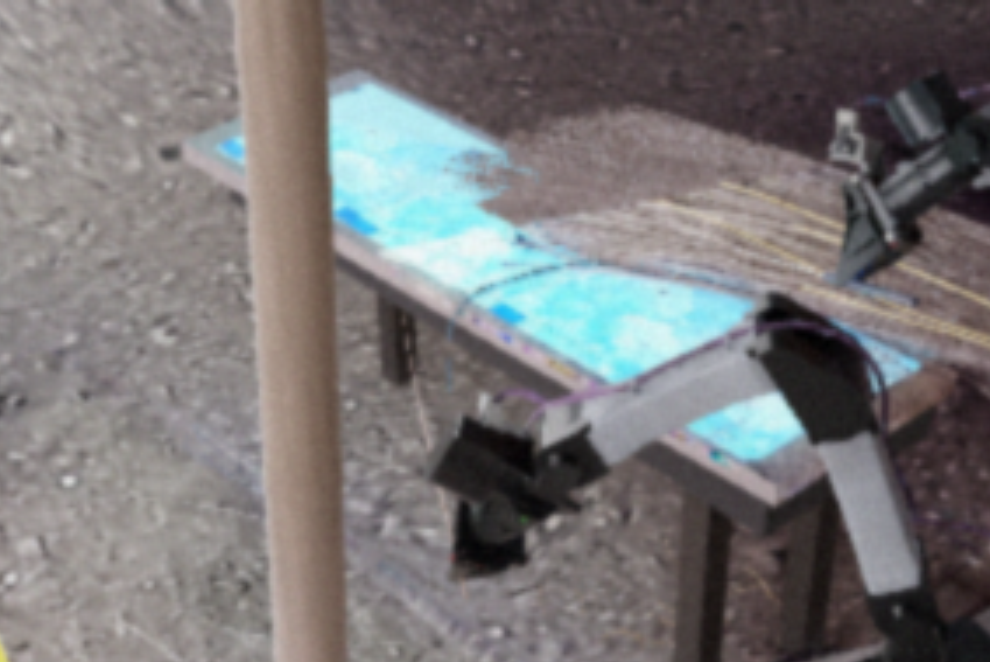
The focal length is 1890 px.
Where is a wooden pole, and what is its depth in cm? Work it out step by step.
Position in the image: (302, 362)
Opposite edges: (269, 561), (345, 558)
Size in the image = √((345 - 269)² + (561 - 558)²) = 76 px
Physical size ≈ 6.7 cm
Distance = focal length · physical size / size in the image = 1890 · 6.7 / 76 = 166.6 cm
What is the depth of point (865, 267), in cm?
218.0
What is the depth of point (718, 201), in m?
2.508
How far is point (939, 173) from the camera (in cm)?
211.5
